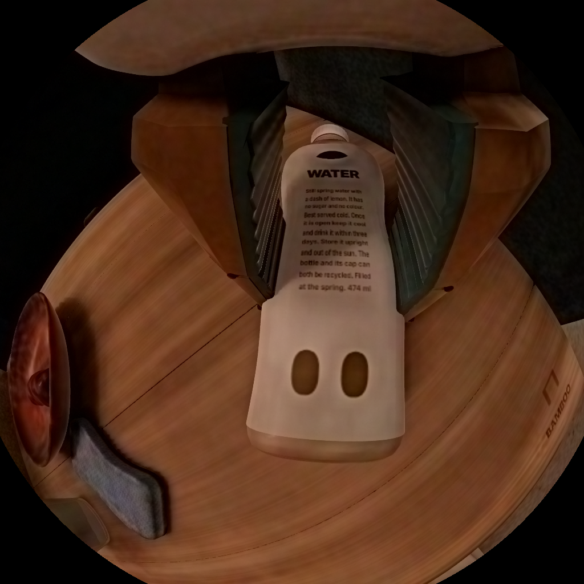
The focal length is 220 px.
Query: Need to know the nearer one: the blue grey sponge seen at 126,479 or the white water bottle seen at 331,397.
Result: Going with the white water bottle.
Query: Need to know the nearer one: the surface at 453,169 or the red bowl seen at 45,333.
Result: Going with the surface at 453,169.
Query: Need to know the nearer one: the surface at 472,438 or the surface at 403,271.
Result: Going with the surface at 403,271.
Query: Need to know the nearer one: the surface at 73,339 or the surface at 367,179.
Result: Going with the surface at 367,179.
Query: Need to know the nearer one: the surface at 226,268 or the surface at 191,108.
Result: Going with the surface at 191,108.
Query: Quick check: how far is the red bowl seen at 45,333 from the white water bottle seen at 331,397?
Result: Roughly 13.9 inches.
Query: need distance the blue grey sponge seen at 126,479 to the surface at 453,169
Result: Around 9.1 inches.
